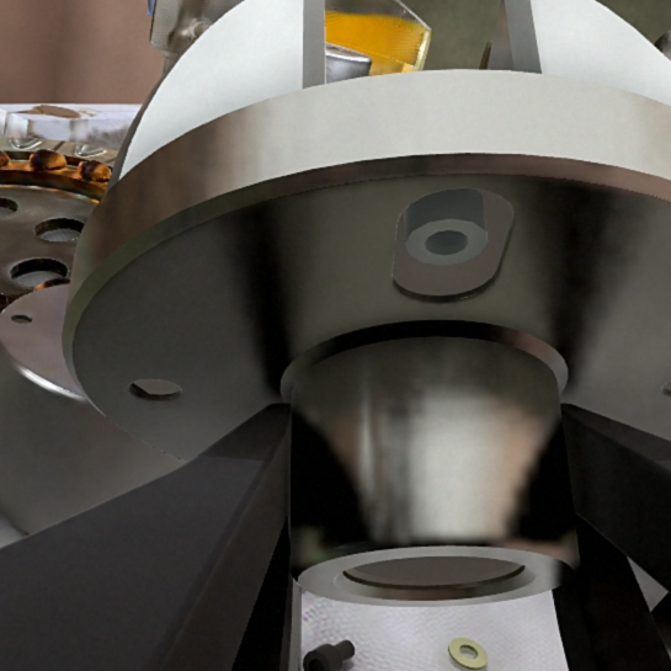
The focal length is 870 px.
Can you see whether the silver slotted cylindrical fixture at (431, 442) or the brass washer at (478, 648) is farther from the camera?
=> The brass washer.
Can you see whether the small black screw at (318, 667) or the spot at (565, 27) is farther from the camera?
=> The small black screw at (318, 667).
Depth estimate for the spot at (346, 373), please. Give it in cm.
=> ~8.8 centimeters.
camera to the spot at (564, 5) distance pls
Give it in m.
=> ~0.103 meters.
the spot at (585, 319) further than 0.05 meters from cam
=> Yes.
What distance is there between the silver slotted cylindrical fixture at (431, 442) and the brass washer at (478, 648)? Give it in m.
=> ~0.161 meters.
